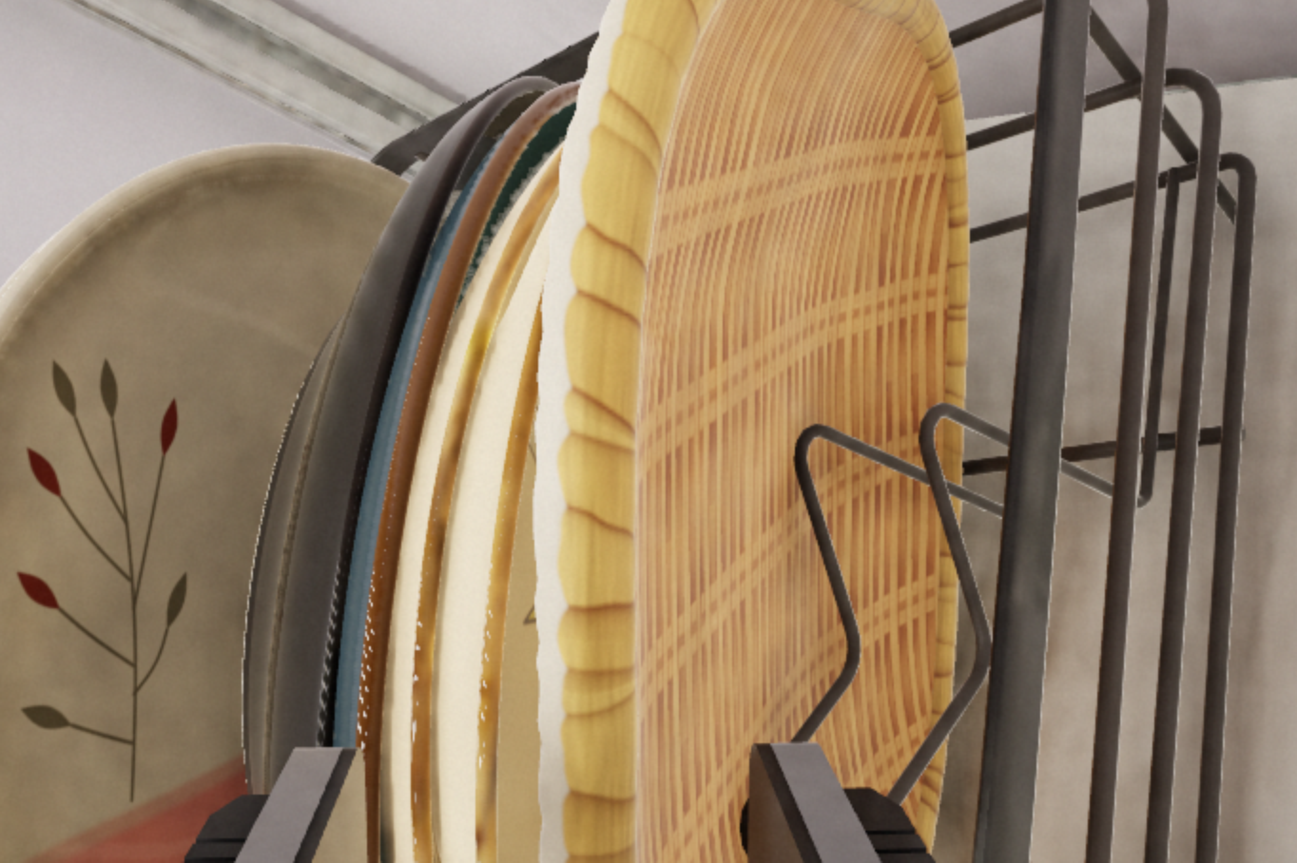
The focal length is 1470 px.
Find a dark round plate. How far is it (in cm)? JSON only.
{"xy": [312, 447], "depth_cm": 23.0}
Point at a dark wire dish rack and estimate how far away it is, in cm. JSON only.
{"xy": [1048, 253], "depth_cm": 21.8}
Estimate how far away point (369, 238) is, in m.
0.371
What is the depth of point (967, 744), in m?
0.340
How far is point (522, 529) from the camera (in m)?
0.227
